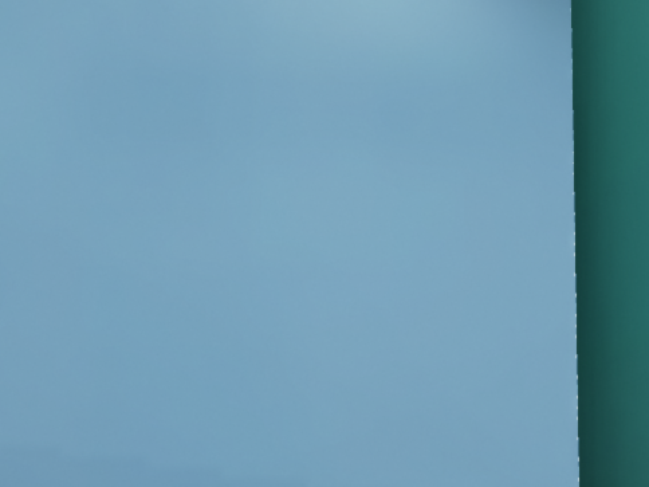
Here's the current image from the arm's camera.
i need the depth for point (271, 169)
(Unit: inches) ~4.5in
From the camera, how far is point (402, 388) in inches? ~4.4in
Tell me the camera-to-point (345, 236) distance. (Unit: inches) ~4.5in
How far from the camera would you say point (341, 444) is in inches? ~4.4in
